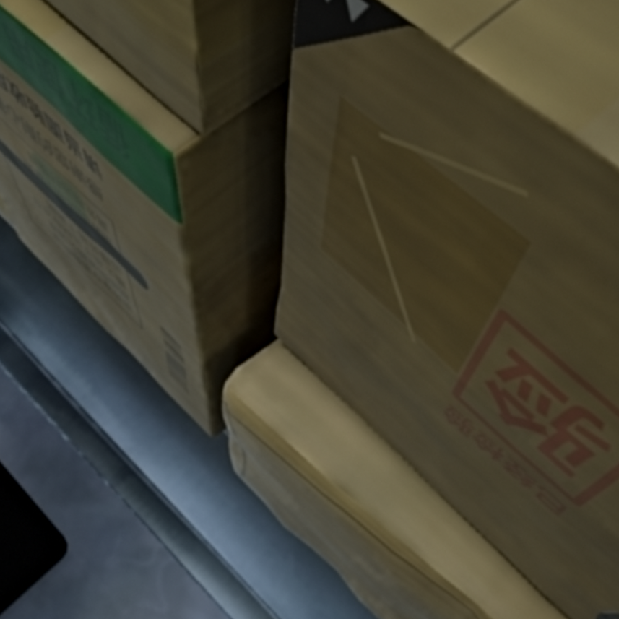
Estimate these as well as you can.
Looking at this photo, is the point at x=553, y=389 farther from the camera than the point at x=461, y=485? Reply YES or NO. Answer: NO
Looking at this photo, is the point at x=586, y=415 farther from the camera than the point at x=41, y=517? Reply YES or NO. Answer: NO
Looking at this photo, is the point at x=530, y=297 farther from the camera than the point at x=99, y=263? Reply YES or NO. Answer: NO
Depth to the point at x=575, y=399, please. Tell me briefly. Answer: Estimated at 14.1 centimetres.
